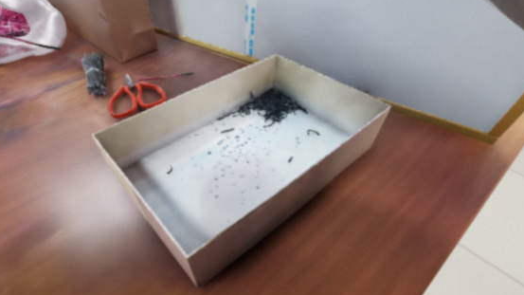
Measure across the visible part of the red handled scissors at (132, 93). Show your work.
Actual size ~ 6.7 cm
Opposite edges: (110, 101), (155, 85)
Size in the image = sqrt((155 - 110)**2 + (101 - 85)**2) = 48 px
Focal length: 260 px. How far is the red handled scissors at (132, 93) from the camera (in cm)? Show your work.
Depth = focal length * actual size / size in the image = 260 * 6.7 / 48 = 36.3 cm
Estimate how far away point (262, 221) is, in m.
0.21
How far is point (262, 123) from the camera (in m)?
0.33
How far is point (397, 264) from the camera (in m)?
0.21
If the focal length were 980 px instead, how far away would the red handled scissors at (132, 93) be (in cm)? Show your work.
Depth = focal length * actual size / size in the image = 980 * 6.7 / 48 = 136.8 cm
